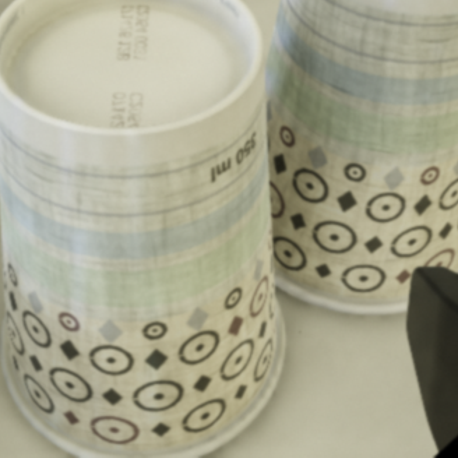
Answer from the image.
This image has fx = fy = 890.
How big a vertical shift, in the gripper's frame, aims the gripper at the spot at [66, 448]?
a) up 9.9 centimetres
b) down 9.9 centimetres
b
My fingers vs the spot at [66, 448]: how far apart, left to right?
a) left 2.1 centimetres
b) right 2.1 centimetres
a
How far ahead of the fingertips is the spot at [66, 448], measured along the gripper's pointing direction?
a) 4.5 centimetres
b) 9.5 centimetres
b
